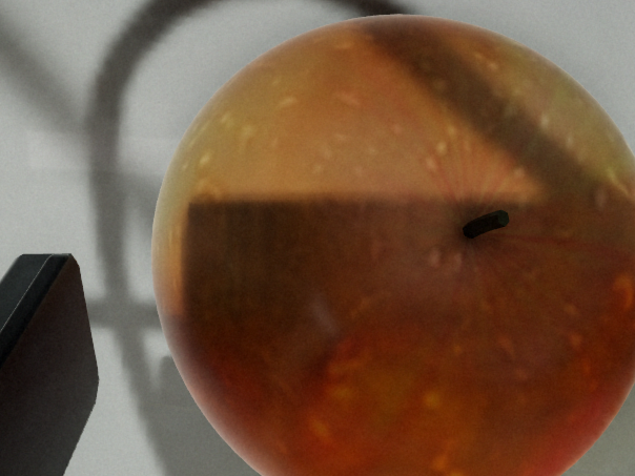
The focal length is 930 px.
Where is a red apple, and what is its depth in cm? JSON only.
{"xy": [437, 171], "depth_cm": 11.0}
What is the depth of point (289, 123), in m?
0.11
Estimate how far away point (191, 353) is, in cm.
11.4
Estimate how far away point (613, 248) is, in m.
0.11
